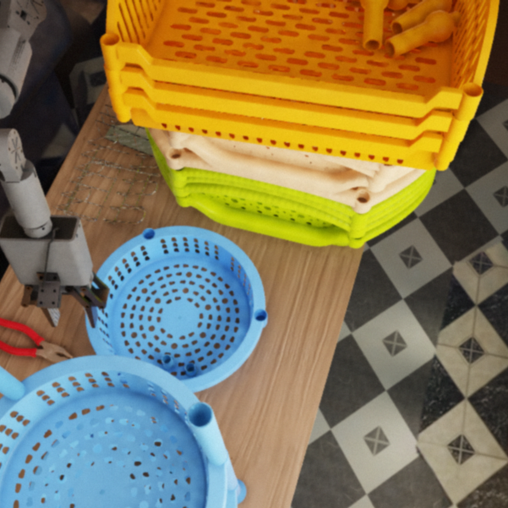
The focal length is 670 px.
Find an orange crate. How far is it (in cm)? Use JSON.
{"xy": [444, 152], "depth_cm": 82.0}
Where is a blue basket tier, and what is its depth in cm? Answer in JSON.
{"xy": [182, 316], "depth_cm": 114.2}
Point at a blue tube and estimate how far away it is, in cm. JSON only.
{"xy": [195, 416], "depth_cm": 57.6}
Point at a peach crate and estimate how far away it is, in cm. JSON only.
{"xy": [384, 182], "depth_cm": 94.3}
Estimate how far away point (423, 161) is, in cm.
86.6
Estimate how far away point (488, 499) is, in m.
1.703
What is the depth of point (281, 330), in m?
1.134
